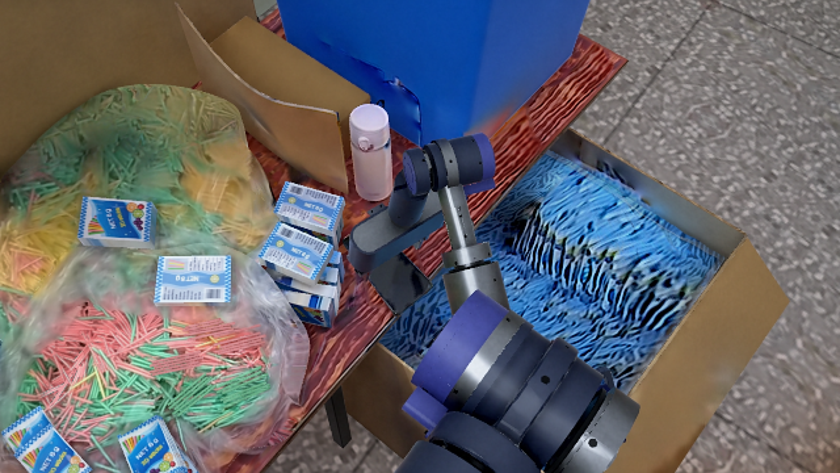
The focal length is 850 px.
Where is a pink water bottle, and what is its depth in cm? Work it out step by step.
Position in the image: (379, 170)
Opposite edges: (354, 170), (392, 168)
Size in the image = √((392 - 354)² + (170 - 168)²) = 38 px
Physical size ≈ 6.3 cm
Depth = focal length × physical size / size in the image = 850 × 6.3 / 38 = 140.9 cm
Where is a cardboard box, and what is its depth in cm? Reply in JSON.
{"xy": [303, 133], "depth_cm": 134.1}
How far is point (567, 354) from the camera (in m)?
0.648
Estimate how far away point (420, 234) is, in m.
1.219
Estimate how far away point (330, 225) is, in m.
1.334
